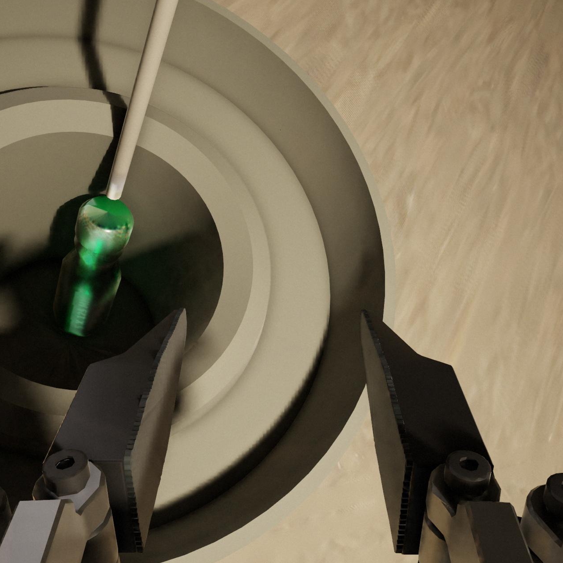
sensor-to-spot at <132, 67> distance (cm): 25.0
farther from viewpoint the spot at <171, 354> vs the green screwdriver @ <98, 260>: green screwdriver @ <98, 260>
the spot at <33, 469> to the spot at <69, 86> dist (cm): 13.8
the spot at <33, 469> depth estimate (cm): 19.2
